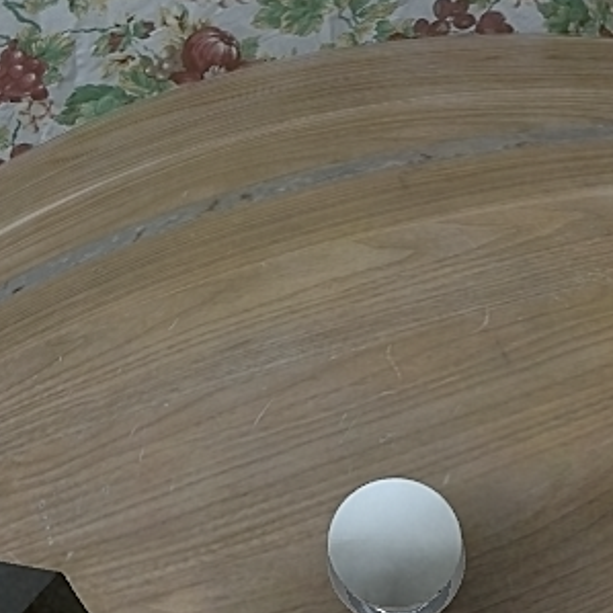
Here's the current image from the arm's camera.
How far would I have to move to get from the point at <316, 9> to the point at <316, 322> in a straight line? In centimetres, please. Somewhere around 42.0 centimetres.
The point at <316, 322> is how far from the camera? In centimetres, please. The depth is 27.2 centimetres.
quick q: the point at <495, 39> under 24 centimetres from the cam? No
